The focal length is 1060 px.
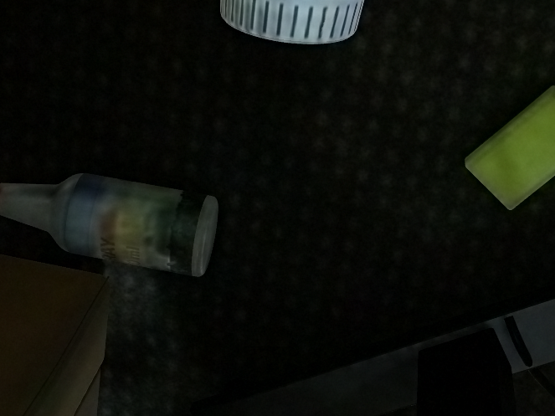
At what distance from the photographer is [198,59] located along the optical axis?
106.5 cm

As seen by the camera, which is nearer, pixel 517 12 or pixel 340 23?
pixel 340 23

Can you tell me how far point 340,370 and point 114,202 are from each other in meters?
0.29

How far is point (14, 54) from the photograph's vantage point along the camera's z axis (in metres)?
1.09

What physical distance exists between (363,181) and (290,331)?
199 millimetres

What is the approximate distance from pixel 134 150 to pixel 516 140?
0.39m

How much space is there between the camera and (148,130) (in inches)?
43.50

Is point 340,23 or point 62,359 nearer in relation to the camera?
point 340,23

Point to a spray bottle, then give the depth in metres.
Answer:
(153,235), 1.061 metres

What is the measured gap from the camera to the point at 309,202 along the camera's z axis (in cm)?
111.3

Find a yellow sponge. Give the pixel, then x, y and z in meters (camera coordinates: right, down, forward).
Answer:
(510, 158), at (0.225, -0.048, 1.038)

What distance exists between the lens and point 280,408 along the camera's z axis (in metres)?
1.13

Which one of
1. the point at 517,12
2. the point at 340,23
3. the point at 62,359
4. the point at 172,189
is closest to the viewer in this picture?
the point at 340,23

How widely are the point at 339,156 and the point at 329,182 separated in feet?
0.10

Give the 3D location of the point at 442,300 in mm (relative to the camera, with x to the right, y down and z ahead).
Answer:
(175, 98, 1138)

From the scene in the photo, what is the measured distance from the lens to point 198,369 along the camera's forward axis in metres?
1.22

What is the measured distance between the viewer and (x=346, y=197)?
3.625ft

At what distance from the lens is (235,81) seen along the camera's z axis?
1.07 m

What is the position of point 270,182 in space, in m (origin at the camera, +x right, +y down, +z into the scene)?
(-0.007, -0.026, 1.110)
